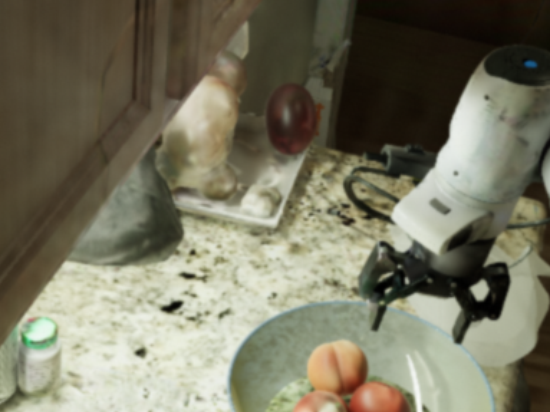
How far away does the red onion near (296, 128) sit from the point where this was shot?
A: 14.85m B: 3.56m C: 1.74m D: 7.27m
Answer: C: 1.74m
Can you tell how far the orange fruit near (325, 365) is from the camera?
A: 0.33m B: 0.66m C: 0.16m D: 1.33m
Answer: D: 1.33m
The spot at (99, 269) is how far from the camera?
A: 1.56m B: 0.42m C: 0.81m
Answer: A: 1.56m
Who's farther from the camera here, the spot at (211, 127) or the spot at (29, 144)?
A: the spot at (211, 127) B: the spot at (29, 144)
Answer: A: the spot at (211, 127)
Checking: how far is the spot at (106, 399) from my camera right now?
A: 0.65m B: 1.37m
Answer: B: 1.37m
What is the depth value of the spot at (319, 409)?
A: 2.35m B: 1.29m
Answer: B: 1.29m
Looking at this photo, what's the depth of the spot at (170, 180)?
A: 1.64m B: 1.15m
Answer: A: 1.64m
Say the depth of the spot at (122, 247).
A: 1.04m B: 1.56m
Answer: B: 1.56m
